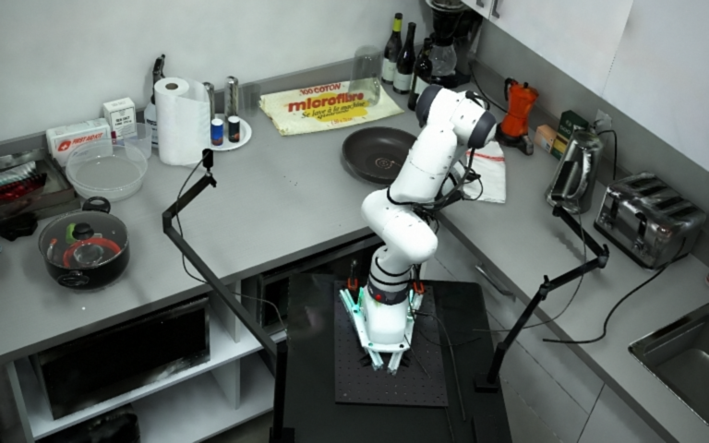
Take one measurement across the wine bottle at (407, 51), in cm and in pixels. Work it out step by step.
Physical size ≈ 29.9 cm
Edge pixels: (399, 94), (414, 23)
Apparent size = √((414 − 399)² + (94 − 23)²) = 73 px
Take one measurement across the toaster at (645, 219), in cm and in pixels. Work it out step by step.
Physical size ≈ 34.0 cm
Edge pixels: (606, 190), (689, 251)
Apparent size = √((689 − 606)² + (251 − 190)²) = 103 px
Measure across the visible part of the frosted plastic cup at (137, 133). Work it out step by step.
Physical size ≈ 11.0 cm
Edge pixels: (126, 125), (151, 144)
Apparent size = √((151 − 126)² + (144 − 125)²) = 31 px
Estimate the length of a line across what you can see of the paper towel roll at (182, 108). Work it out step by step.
Physical size ≈ 30.5 cm
Edge pixels: (180, 76), (186, 165)
Apparent size = √((186 − 180)² + (165 − 76)²) = 89 px
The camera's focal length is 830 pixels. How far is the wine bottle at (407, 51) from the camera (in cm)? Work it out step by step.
Depth = focal length × physical size / apparent size = 830 × 29.9 / 73 = 340.0 cm
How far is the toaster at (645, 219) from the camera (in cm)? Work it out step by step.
Depth = focal length × physical size / apparent size = 830 × 34.0 / 103 = 274.0 cm
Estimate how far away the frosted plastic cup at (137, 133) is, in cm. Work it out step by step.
Depth = focal length × physical size / apparent size = 830 × 11.0 / 31 = 294.5 cm
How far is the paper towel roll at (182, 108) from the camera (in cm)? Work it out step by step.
Depth = focal length × physical size / apparent size = 830 × 30.5 / 89 = 284.4 cm
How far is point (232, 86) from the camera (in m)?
2.918
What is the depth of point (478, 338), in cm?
245.0
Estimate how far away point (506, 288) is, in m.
2.688
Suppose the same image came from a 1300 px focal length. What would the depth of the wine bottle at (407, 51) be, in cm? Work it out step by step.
Depth = focal length × physical size / apparent size = 1300 × 29.9 / 73 = 532.5 cm
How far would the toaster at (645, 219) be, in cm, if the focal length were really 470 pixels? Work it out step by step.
Depth = focal length × physical size / apparent size = 470 × 34.0 / 103 = 155.1 cm
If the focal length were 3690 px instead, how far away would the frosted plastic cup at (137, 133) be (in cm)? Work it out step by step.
Depth = focal length × physical size / apparent size = 3690 × 11.0 / 31 = 1309.4 cm
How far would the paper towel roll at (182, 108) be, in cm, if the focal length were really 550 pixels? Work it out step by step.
Depth = focal length × physical size / apparent size = 550 × 30.5 / 89 = 188.5 cm
